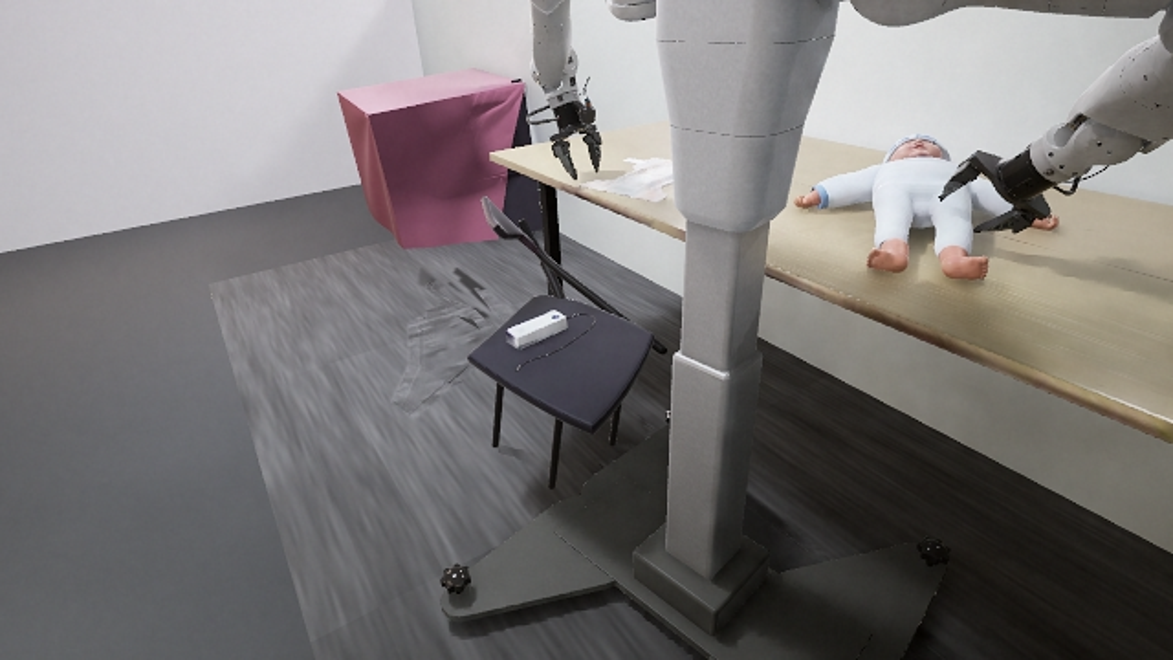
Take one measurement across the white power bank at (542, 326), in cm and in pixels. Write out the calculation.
Real size ≈ 16.0 cm
Edge pixels: (507, 341), (565, 317)
Apparent size = √((565 − 507)² + (341 − 317)²) = 63 px
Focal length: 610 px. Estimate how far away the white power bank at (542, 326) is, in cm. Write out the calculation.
Depth = focal length × real size ÷ apparent size = 610 × 16.0 ÷ 63 = 154.9 cm
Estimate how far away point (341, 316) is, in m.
2.63
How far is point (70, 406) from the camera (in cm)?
212.2
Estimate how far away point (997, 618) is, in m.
1.28
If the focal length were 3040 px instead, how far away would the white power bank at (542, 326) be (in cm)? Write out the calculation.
Depth = focal length × real size ÷ apparent size = 3040 × 16.0 ÷ 63 = 772.1 cm
